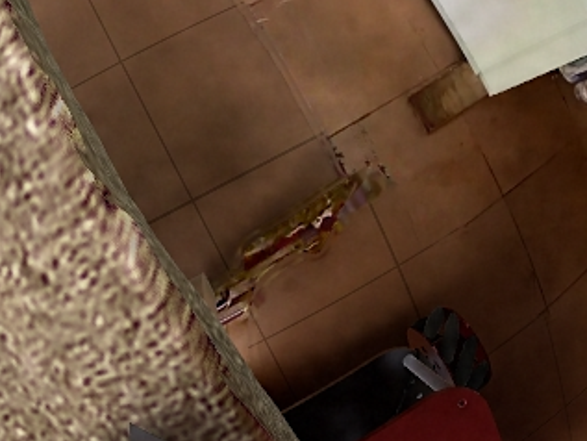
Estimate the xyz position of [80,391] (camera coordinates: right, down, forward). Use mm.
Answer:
(-46, 39, 93)

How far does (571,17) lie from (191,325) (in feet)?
2.73

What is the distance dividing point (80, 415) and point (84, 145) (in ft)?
0.20

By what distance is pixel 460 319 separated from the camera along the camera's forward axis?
778 mm

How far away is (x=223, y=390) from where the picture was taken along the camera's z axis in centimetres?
10.0

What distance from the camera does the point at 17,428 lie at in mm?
90

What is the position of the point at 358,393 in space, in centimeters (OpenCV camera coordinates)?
(11.2, 27.9, 73.0)

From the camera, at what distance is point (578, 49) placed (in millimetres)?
682

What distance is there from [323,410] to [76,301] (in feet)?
2.29

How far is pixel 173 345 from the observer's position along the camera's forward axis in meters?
0.10

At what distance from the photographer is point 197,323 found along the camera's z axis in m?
0.10

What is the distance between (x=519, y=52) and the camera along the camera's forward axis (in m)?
0.80

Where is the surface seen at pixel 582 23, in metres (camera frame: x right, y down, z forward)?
(0.499, -0.314, 0.645)

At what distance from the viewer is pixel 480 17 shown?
0.83 meters

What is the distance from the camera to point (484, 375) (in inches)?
29.24
